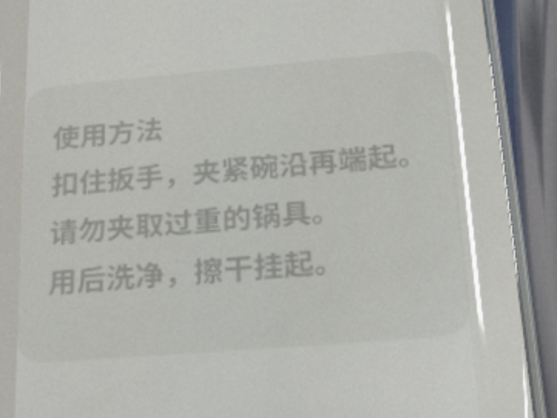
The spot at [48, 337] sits 0.15 m from the camera.
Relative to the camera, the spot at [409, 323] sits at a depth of 0.14 m.
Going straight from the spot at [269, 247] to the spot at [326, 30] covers 0.03 m.
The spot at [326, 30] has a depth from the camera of 0.16 m.
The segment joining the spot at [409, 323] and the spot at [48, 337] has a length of 0.05 m.
